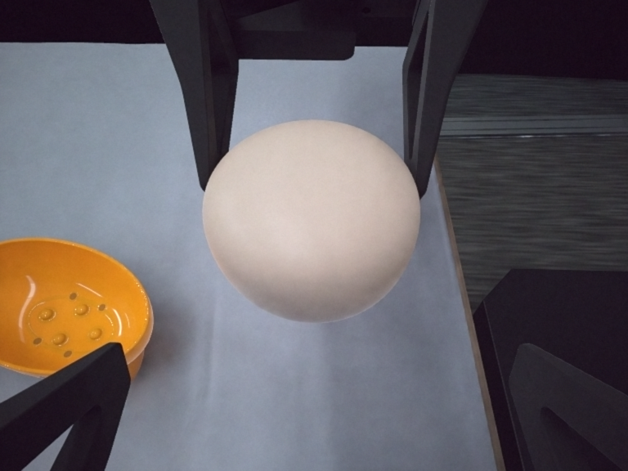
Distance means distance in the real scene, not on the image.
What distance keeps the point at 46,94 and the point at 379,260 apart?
18.74 inches

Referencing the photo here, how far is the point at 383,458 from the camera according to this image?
0.787 feet

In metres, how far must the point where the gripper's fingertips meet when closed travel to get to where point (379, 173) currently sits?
0.055

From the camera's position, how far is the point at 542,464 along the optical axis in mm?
95

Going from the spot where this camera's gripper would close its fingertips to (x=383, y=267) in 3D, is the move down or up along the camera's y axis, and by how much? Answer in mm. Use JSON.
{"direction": "up", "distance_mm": 24}

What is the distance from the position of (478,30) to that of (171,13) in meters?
1.451

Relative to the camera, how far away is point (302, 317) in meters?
0.126

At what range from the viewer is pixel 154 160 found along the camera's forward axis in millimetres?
387

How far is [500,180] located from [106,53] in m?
1.015

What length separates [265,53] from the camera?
188 millimetres

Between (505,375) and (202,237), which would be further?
(505,375)

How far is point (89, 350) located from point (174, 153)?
0.658ft

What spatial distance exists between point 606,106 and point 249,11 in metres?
1.554

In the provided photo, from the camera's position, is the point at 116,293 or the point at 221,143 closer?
the point at 221,143

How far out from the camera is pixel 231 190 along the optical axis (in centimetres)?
12.2

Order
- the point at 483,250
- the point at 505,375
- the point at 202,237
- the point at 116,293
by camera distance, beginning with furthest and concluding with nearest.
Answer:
the point at 483,250 → the point at 505,375 → the point at 202,237 → the point at 116,293

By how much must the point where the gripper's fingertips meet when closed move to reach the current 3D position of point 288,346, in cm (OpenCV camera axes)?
(-1.9, 4.1, 17.1)

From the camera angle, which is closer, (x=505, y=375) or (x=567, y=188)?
(x=505, y=375)

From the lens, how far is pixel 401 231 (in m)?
0.119

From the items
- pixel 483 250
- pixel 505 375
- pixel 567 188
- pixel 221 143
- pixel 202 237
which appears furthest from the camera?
pixel 567 188

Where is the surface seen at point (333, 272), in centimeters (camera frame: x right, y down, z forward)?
(0.5, 1.0, 11.2)

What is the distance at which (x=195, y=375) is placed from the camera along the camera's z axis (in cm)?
26.8

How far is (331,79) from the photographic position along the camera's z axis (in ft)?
1.521

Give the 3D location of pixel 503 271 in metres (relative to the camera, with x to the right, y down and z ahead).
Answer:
(0.443, 0.083, 0.991)

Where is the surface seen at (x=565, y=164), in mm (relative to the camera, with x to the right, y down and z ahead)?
(715, -201, 1204)

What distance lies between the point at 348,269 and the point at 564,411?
0.185 feet

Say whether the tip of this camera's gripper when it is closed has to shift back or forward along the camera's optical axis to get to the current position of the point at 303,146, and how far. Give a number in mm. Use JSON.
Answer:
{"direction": "forward", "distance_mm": 20}
